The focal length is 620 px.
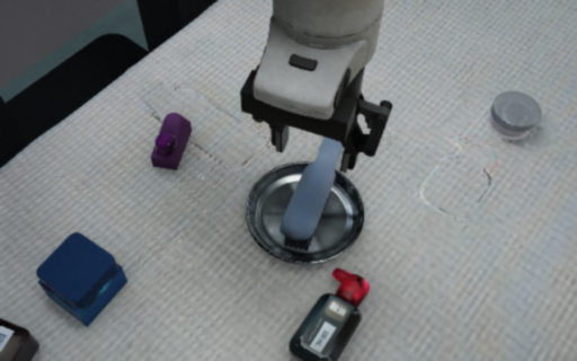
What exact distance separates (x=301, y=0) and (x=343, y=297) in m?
0.341

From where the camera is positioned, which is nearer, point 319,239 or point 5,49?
point 319,239

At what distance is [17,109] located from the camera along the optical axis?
5.152 ft

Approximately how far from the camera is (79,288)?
641 mm

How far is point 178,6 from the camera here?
1.158 metres

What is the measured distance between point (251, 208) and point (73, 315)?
23.2 cm

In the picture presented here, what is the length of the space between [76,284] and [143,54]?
1.143 metres

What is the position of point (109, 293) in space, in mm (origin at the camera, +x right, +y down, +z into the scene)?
(-196, 124, 683)

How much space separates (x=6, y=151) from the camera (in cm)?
104.3

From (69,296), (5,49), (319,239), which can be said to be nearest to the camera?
(69,296)

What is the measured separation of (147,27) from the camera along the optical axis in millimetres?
1314

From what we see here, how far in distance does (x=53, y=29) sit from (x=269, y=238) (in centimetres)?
150.7

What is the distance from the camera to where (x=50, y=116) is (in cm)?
156.0

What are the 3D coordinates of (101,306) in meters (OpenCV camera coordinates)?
(-0.204, 0.137, 0.682)

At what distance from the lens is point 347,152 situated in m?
0.624

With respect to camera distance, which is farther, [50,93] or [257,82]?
[50,93]

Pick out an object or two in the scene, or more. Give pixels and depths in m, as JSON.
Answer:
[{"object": "small round container", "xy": [512, 137], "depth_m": 0.820}, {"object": "dark green bottle", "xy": [331, 311], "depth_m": 0.657}, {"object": "blue block", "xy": [79, 272], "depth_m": 0.651}, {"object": "blue-grey utensil", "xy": [320, 179], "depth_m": 0.730}, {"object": "purple block", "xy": [172, 139], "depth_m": 0.771}]

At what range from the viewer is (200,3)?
120.1 cm
